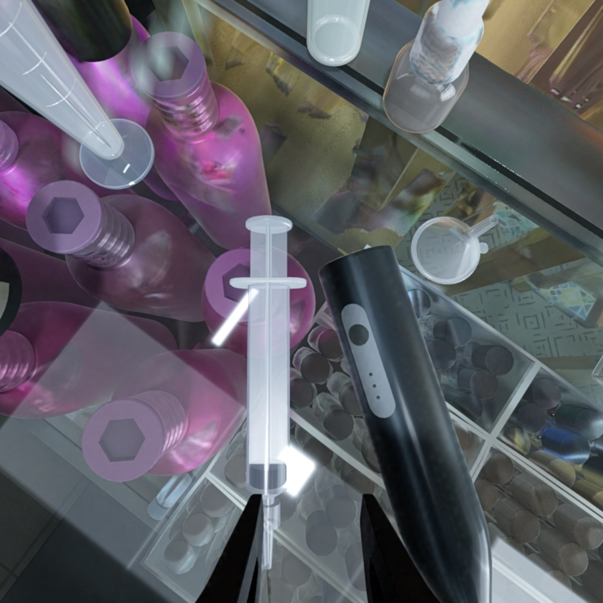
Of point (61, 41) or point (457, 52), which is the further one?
point (61, 41)

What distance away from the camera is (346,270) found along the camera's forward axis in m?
0.124

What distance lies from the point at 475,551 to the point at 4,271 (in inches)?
7.80

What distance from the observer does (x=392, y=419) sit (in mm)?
119

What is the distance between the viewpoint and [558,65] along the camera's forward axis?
1.001 metres

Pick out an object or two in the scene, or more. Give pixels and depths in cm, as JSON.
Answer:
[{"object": "tall plastic measuring cylinder", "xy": [34, 54], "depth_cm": 9.5}, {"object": "dropper bottle", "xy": [431, 106], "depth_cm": 14.1}, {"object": "small clear plastic funnel", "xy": [433, 250], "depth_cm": 14.4}, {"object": "syringe", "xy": [268, 259], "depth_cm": 13.7}]

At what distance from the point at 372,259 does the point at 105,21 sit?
5.85 inches

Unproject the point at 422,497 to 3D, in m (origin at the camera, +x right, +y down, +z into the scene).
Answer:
(0.039, 0.064, 0.116)

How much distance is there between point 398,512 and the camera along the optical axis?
0.403ft

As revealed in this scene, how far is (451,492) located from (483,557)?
23 millimetres

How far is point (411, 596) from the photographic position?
72mm

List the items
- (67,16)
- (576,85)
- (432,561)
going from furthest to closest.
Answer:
(576,85) → (67,16) → (432,561)

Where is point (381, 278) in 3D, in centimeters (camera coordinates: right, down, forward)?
(2.8, -0.8, 12.3)

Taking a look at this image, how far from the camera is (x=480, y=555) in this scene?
115 millimetres

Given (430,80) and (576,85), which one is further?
(576,85)

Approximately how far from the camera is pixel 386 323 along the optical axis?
0.121 m

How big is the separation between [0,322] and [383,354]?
149mm

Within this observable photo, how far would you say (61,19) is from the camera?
5.52 inches
